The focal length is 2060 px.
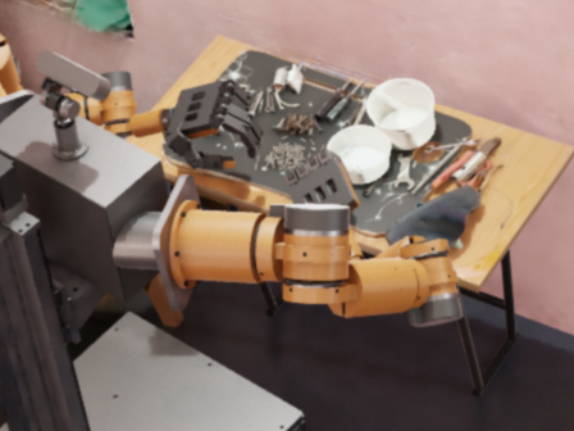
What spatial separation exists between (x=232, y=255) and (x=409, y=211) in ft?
2.54

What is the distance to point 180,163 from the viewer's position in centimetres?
466.8

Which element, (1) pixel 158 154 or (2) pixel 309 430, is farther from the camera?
(2) pixel 309 430

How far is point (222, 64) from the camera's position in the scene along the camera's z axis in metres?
4.92

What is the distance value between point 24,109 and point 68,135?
185 millimetres

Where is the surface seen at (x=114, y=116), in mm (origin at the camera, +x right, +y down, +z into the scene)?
(-383, -221, 4574)

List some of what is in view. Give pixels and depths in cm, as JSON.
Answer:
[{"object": "white bucket", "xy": [400, 114], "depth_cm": 470.4}, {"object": "silver wrench", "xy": [405, 163], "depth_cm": 459.5}, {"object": "black screwdriver", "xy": [326, 105], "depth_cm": 473.4}, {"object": "red-handled pliers", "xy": [483, 169], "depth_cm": 456.5}]

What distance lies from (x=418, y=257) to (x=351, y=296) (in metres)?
0.22

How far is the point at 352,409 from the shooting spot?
5.09 m

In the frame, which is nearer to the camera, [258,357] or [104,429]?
[104,429]

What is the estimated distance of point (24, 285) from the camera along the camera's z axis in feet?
13.00

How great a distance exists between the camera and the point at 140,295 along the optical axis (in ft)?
17.80

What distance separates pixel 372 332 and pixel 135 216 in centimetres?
145.7

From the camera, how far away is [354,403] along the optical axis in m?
5.10

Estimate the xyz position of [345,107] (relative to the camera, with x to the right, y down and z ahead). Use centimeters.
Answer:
(13.5, -25.1, 475.8)

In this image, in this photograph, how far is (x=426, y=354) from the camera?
5.19 metres

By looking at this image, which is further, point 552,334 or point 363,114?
point 552,334

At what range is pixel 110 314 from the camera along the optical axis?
538.8 centimetres
